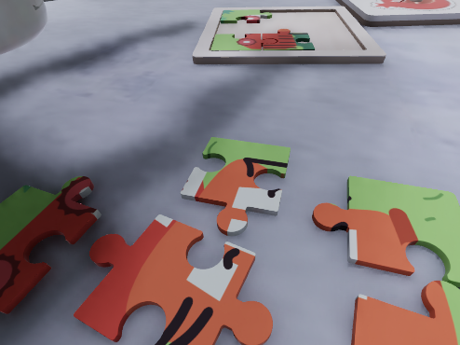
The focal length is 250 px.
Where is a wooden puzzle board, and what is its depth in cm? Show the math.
Location: (340, 29)
Edges: (201, 35), (370, 35)
Size in pixels = 370 - 201 = 169 px
Actual size ≈ 10.7 cm
Depth = focal length · actual size / size in pixels = 250 · 10.7 / 169 = 15.8 cm
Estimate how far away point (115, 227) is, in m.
0.071
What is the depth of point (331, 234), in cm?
6.8
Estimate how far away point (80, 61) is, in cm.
15.2
